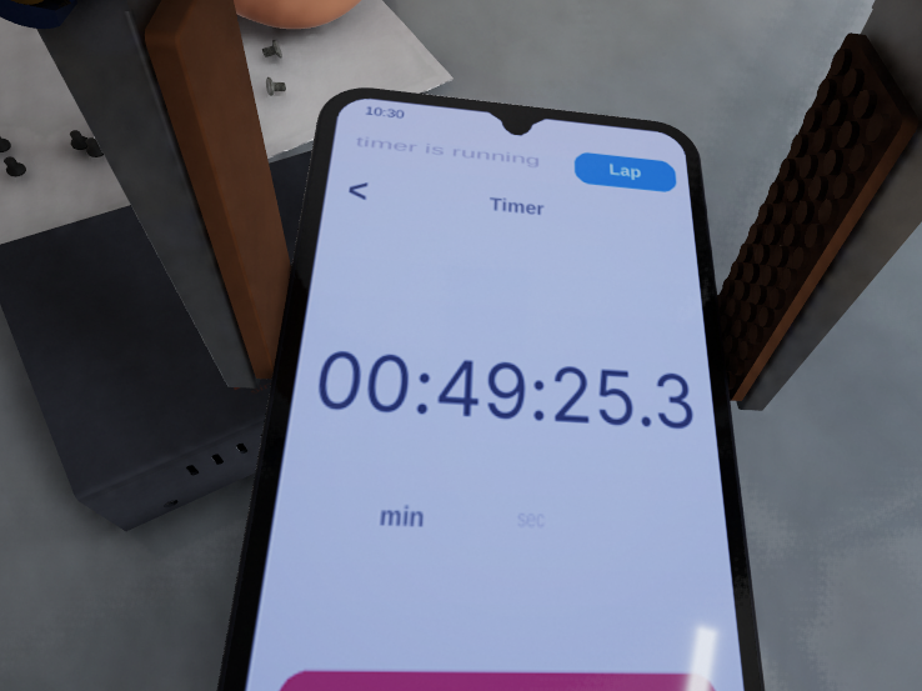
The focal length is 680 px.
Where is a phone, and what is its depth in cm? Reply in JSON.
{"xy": [449, 542], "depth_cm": 9.7}
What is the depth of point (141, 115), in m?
0.07
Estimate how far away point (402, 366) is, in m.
0.11
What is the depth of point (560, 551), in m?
0.10
